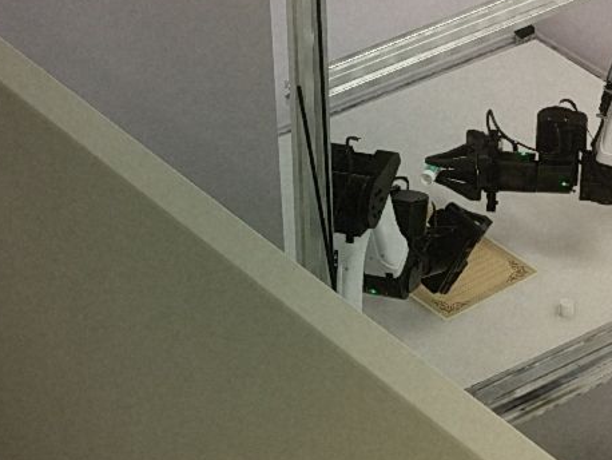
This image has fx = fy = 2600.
Which is at less depth: the surface at x=449, y=278 or the surface at x=334, y=66?
=> The surface at x=334, y=66.
If you measured from the camera, would the surface at x=417, y=88 or the surface at x=549, y=341 be closer?
=> The surface at x=549, y=341.
Guess how far the surface at x=469, y=304 is from the lens. (Unit: centimetres) A rough figure will do.
=> Around 366 cm.
